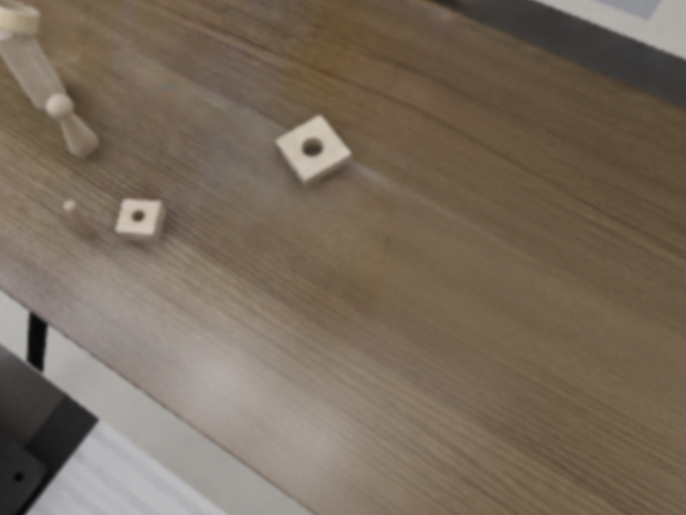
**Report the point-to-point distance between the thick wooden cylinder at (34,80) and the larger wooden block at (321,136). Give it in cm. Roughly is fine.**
23

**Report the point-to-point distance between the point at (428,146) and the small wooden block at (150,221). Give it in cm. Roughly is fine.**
22

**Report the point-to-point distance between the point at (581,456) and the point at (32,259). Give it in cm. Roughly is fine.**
41

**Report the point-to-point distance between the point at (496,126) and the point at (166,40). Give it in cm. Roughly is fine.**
29

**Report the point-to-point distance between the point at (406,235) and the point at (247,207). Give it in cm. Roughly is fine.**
12

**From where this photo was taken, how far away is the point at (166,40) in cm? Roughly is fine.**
63

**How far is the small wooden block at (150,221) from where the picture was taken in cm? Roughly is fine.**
54

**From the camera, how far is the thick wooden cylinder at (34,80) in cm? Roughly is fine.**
57

